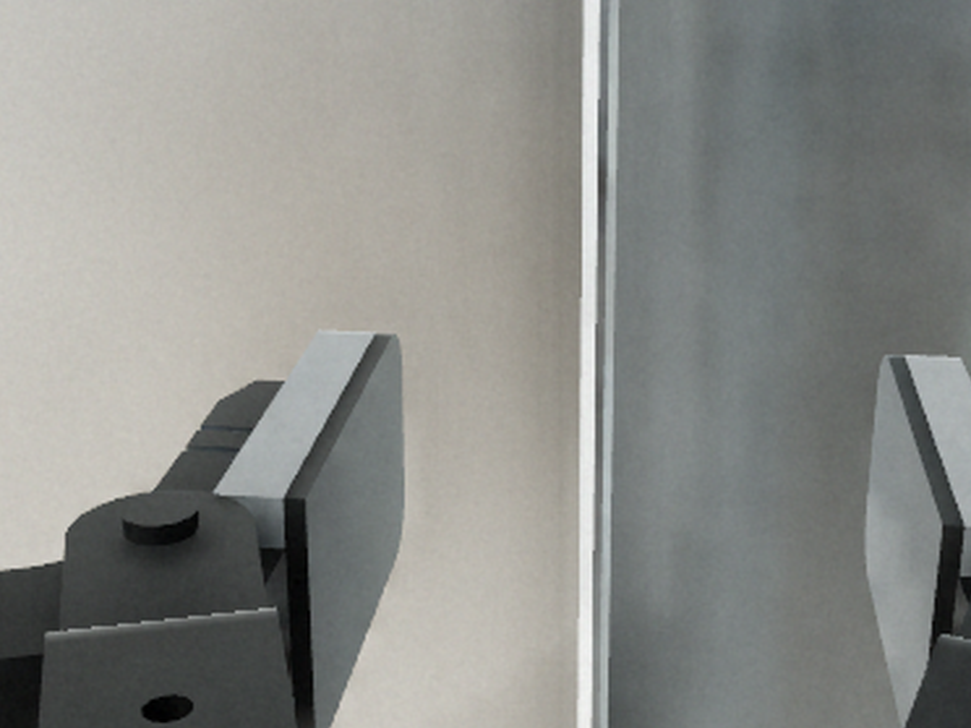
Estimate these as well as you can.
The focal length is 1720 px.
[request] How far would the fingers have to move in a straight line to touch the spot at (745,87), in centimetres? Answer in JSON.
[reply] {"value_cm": 8.5}
